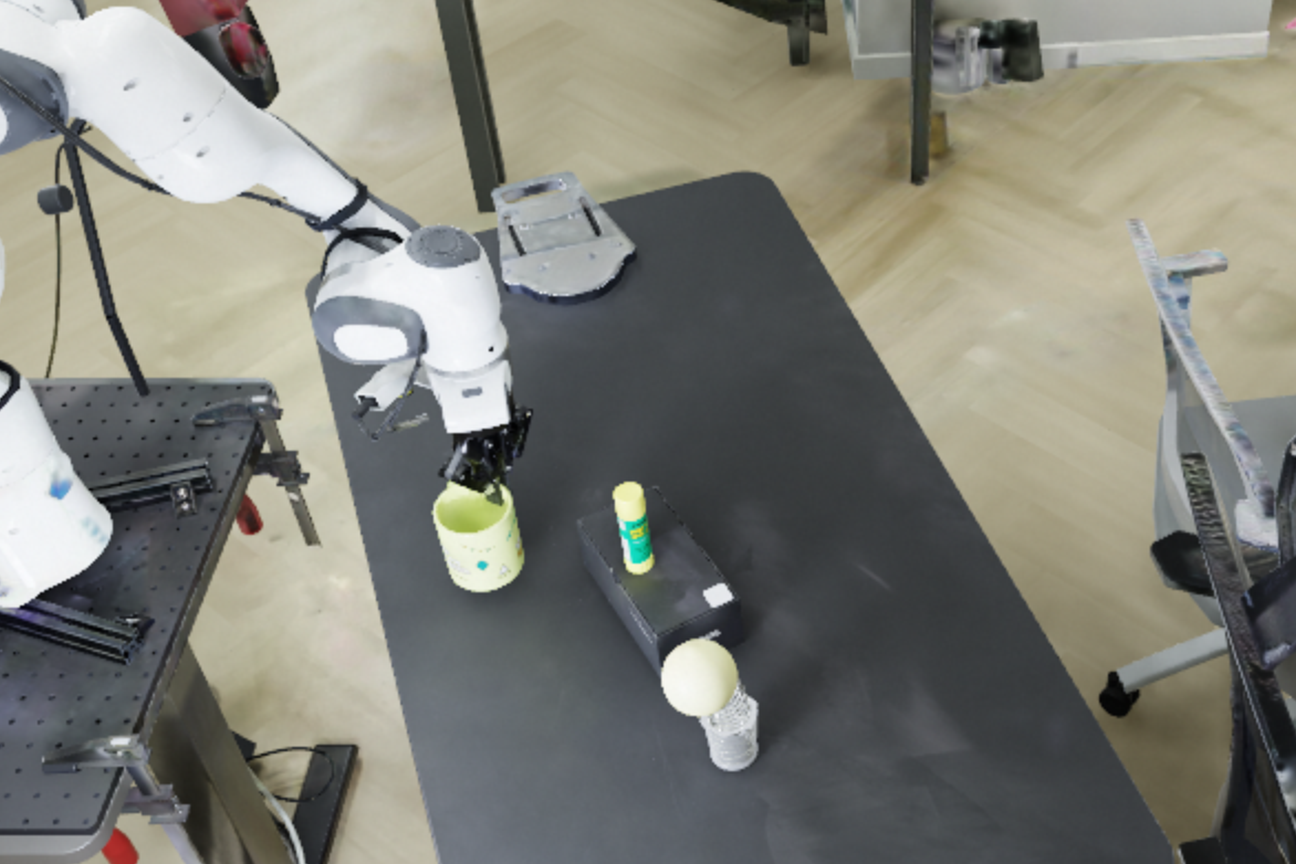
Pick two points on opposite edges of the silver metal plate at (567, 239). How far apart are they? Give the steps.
Real size ≈ 16.9 cm
Opposite edges: (499, 252), (619, 228)
Size in the image = sqrt((619 - 499)^2 + (252 - 228)^2) = 122 px
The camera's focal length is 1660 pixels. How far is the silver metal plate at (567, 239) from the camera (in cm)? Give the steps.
Depth = focal length * real size / size in the image = 1660 * 16.9 / 122 = 230.0 cm
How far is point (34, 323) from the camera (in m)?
3.360
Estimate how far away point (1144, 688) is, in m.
2.700
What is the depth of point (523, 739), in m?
1.750
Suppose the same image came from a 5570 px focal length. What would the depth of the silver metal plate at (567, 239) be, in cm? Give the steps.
Depth = focal length * real size / size in the image = 5570 * 16.9 / 122 = 771.6 cm
